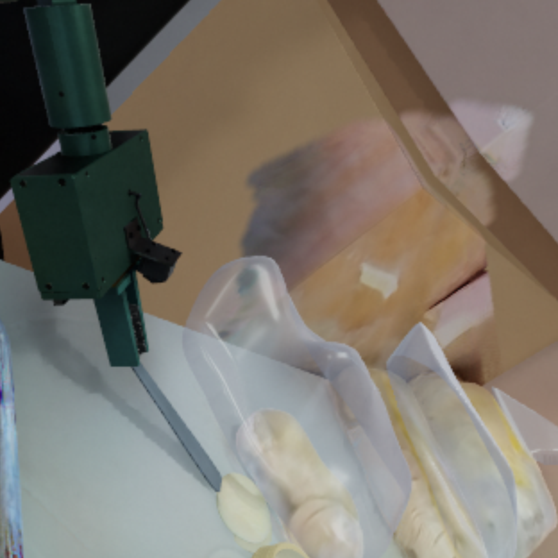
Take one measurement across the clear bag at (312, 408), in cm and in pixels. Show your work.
Physical size ≈ 15.8 cm
Edge pixels: (232, 451), (369, 379)
Apparent size = √((369 - 232)² + (451 - 379)²) = 155 px
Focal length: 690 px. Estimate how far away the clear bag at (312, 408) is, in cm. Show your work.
Distance = focal length × physical size / apparent size = 690 × 15.8 / 155 = 70.3 cm
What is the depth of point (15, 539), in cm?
39.3
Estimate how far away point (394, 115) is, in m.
0.849
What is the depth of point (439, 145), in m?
0.712
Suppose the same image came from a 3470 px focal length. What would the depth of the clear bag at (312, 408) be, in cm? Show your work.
Distance = focal length × physical size / apparent size = 3470 × 15.8 / 155 = 353.7 cm
